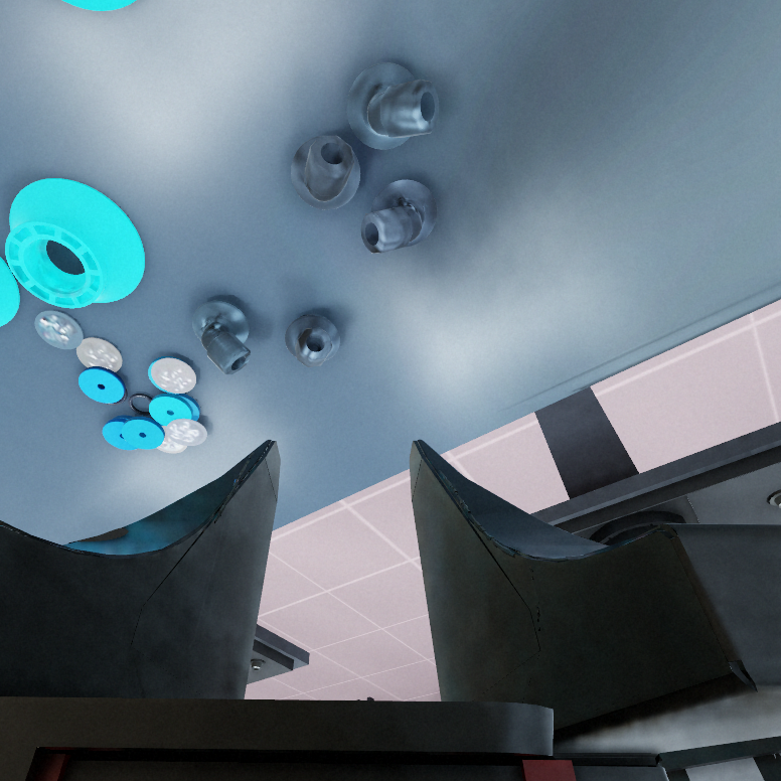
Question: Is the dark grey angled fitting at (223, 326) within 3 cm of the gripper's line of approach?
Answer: no

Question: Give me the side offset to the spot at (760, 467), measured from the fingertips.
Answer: 25.0 cm to the right, roughly.

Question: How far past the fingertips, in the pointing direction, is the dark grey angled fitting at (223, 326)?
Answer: 10.4 cm ahead.

